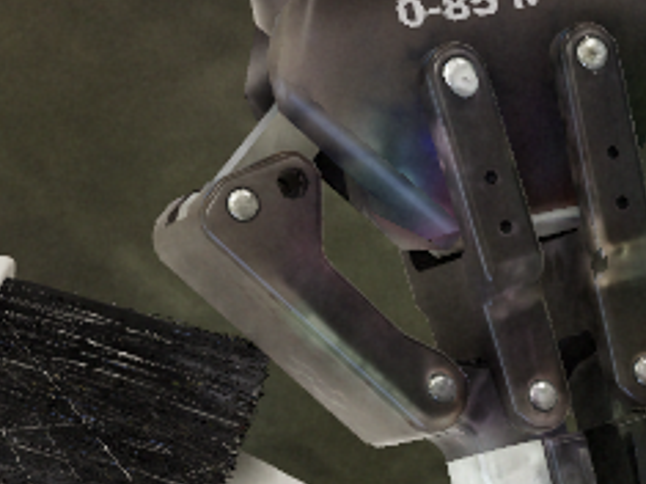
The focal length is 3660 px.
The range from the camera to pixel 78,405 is 80.5 centimeters.
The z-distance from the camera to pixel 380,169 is 63.7 centimeters.
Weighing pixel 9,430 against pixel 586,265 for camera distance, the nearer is pixel 586,265.
